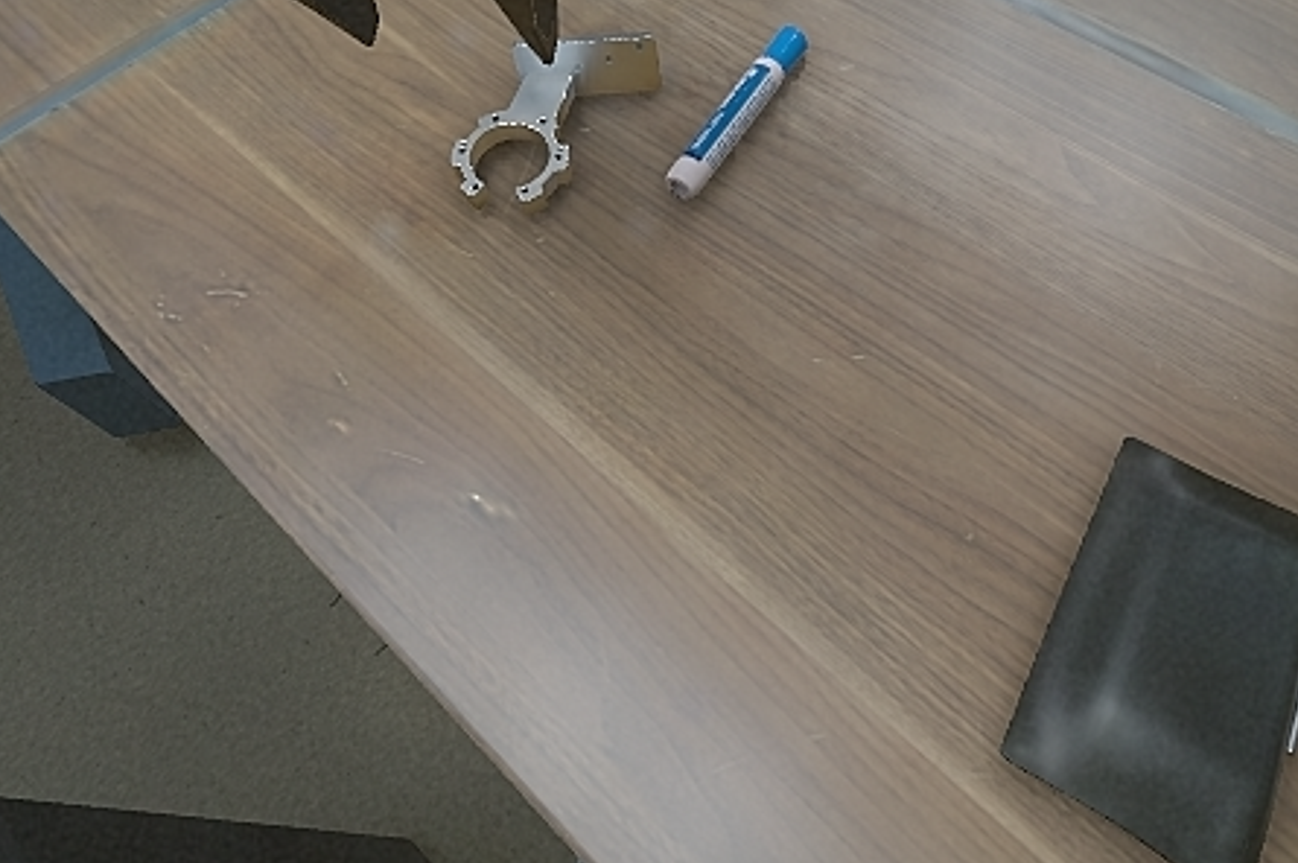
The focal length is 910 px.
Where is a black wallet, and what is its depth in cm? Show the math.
Pixel: (1214, 698)
Edges: (1122, 827), (1253, 495)
Size in pixels = √((1253 − 1122)² + (827 − 495)²) = 357 px
True size ≈ 13.5 cm
Depth = focal length × true size / size in pixels = 910 × 13.5 / 357 = 34.4 cm
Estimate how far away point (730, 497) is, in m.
0.383
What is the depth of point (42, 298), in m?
1.215
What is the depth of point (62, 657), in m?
1.254
